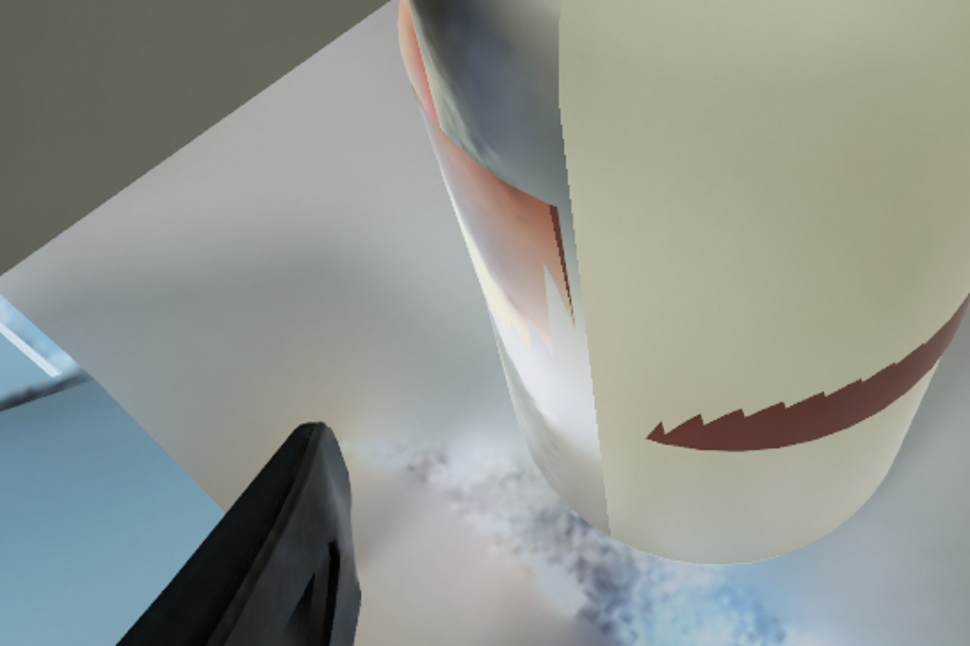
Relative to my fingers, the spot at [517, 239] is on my left.
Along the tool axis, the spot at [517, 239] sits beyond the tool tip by 0.01 meters.
